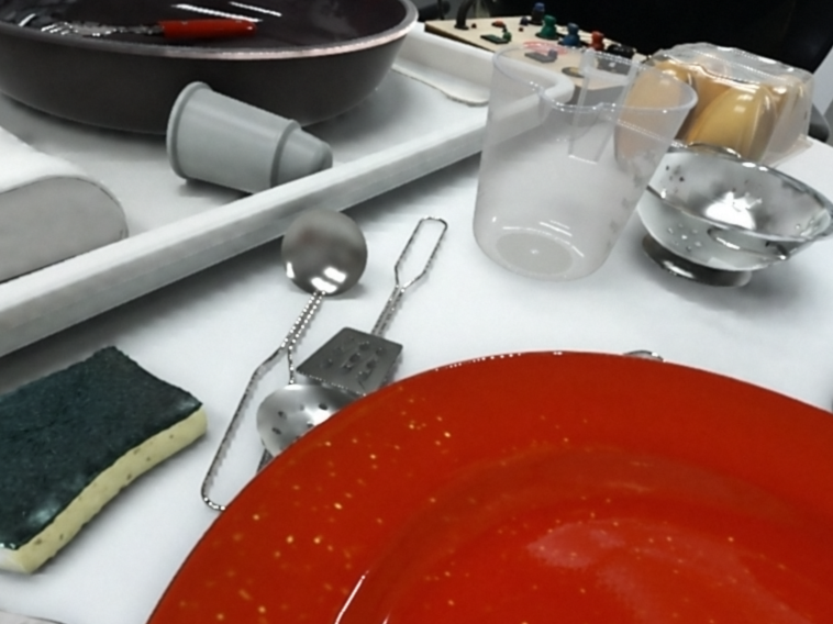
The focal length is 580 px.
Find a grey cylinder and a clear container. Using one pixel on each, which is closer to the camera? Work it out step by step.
Grey cylinder: pixel (235, 134), depth ≈ 26.9 cm
Clear container: pixel (601, 157), depth ≈ 22.2 cm
Comparison: 22.2 < 26.9
Closer to the camera: clear container
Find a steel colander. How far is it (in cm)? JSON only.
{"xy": [704, 196], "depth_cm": 32.7}
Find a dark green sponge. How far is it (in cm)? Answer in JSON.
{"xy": [23, 466], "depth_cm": 15.3}
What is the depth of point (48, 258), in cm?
23.1
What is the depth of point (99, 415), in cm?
16.8
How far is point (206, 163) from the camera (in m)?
0.28
